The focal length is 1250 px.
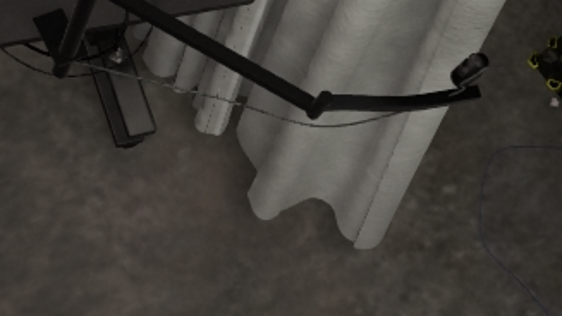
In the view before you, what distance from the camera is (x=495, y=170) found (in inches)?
138.02

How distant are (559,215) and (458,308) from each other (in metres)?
0.44

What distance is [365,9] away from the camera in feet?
8.10

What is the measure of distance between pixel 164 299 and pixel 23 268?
34.3 cm

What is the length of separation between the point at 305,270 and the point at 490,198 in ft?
1.98

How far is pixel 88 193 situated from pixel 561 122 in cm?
140.7

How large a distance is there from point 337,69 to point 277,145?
0.33 metres

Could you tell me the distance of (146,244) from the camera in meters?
3.12

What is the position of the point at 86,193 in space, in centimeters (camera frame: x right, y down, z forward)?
(-47.7, 8.6, 312.3)

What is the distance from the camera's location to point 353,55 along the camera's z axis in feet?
8.48

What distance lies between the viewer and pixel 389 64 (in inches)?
107.64

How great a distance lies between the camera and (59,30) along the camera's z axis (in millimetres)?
2359

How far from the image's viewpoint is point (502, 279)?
3393 mm

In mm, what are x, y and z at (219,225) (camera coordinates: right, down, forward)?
(-156, 172, 3198)

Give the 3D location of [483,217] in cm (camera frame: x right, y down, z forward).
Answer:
(56.2, 16.5, 344.2)

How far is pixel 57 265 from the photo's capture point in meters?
3.04

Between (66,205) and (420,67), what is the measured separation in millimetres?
1016

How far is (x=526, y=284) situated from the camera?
3410 mm
